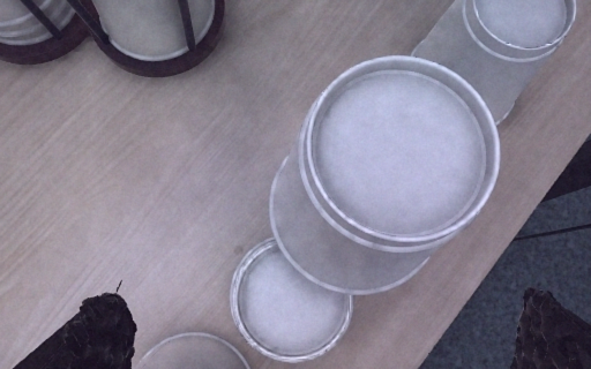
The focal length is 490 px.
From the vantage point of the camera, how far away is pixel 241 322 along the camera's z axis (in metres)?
0.24

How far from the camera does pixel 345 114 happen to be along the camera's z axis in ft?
0.52

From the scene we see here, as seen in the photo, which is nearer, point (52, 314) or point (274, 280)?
point (274, 280)

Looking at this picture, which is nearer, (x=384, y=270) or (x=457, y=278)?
(x=384, y=270)

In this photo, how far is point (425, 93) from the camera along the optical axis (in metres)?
0.16

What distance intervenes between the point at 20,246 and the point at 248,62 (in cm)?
21.9

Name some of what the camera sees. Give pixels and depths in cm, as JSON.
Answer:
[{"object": "cup holder", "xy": [91, 24], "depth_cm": 34.9}]

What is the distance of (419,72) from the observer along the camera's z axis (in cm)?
16.0

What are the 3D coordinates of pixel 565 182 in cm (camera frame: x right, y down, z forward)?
(38.5, -0.2, 70.4)

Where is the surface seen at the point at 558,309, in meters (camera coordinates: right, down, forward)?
(0.046, 0.022, 0.085)

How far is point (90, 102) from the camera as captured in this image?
382 mm

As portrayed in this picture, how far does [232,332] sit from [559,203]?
2.936ft

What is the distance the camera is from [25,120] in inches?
14.93

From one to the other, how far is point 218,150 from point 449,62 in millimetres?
176

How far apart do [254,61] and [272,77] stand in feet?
0.07

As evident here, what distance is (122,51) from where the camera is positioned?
14.64 inches

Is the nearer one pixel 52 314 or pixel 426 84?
pixel 426 84

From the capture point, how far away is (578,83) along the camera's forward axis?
387 mm
